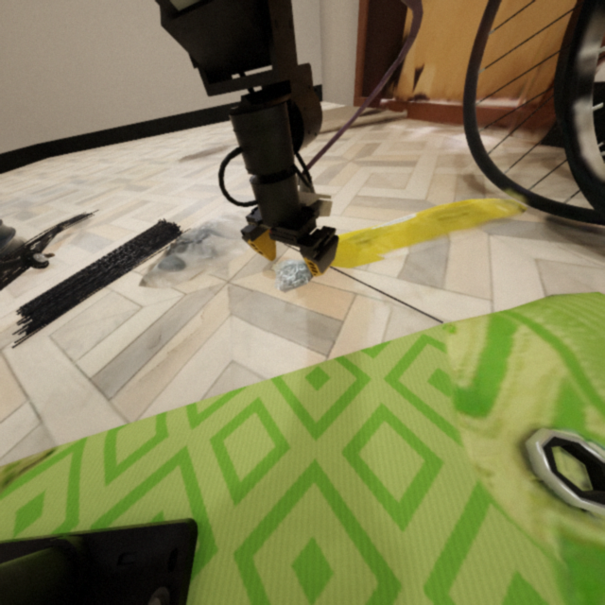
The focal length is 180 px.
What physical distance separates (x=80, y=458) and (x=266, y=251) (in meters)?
0.332

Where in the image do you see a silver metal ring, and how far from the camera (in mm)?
[544, 442], 145 mm

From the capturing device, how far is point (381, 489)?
5.84 inches

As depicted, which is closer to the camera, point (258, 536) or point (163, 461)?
point (258, 536)

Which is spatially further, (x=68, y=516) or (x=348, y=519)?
(x=68, y=516)

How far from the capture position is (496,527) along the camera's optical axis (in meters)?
0.129

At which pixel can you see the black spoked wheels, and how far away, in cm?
[571, 114], 22.9 cm

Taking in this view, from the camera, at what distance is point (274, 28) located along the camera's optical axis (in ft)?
0.424

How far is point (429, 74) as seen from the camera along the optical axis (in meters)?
0.842

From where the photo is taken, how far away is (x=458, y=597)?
0.116 metres

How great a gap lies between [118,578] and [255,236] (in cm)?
34.7

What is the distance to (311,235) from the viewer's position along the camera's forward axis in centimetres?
24.0

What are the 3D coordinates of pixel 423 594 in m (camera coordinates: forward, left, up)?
(0.118, -0.077, -0.186)

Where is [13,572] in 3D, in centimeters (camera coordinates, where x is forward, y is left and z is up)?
(11.0, 17.2, -16.1)

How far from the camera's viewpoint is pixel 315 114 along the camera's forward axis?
22.3cm

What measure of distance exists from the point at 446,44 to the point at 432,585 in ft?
4.805

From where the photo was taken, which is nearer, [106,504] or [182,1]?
[182,1]

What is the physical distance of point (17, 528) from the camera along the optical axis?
6.43 inches

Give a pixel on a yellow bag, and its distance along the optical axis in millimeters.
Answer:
(439, 227), 339 millimeters

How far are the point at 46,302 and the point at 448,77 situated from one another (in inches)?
59.11
